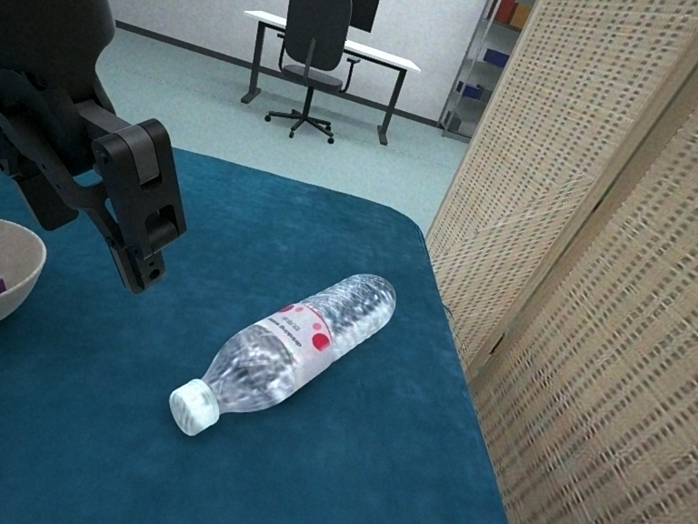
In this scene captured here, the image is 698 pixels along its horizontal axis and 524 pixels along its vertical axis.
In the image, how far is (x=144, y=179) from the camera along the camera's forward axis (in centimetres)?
15.3

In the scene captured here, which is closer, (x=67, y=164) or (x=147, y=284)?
(x=67, y=164)

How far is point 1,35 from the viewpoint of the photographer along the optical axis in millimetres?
123

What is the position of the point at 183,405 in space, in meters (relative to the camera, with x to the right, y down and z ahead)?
(-0.105, 0.090, 0.248)

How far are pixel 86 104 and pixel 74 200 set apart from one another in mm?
41

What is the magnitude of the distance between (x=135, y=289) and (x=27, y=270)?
0.179 metres

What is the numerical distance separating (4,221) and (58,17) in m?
0.272

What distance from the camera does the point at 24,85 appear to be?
144mm

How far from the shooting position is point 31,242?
0.320 metres

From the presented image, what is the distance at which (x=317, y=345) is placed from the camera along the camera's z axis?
0.308 m

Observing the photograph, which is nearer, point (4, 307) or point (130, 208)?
point (130, 208)

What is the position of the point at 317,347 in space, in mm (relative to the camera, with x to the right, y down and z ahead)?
(-25, 67, 307)

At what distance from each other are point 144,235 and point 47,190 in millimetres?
110

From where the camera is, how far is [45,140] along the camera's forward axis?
6.23 inches

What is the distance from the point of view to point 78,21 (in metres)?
0.136

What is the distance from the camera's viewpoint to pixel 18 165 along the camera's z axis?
0.210m

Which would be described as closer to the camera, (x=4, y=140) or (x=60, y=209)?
(x=4, y=140)
